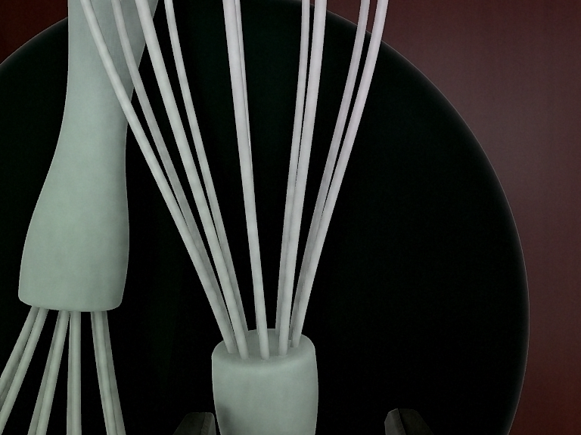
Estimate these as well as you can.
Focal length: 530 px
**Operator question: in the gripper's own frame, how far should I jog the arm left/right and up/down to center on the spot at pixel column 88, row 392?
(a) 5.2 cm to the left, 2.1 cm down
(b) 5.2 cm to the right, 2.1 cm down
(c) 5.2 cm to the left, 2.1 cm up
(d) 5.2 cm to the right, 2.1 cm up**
(a)

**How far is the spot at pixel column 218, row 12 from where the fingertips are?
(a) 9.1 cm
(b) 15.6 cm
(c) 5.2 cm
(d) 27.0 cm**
(a)

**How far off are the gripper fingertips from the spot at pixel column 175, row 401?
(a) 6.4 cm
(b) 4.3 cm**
(b)

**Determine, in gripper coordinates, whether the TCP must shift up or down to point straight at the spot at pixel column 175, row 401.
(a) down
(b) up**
(a)

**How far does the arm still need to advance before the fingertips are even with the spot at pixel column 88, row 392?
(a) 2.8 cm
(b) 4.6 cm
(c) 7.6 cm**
(a)

